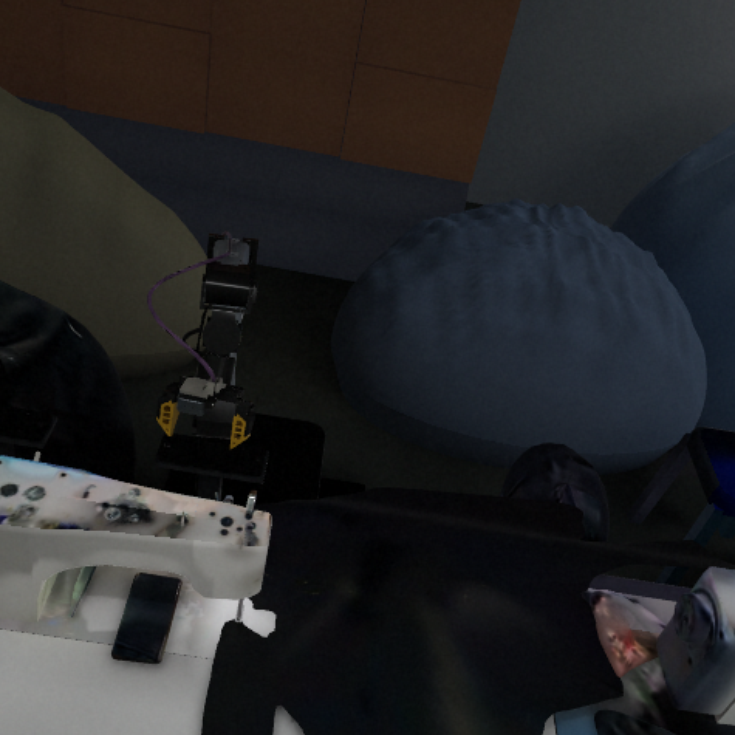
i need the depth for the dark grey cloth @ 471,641 4.3 ft
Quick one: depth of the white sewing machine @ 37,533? 3.8 ft
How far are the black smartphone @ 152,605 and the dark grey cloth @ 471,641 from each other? 1.7 ft
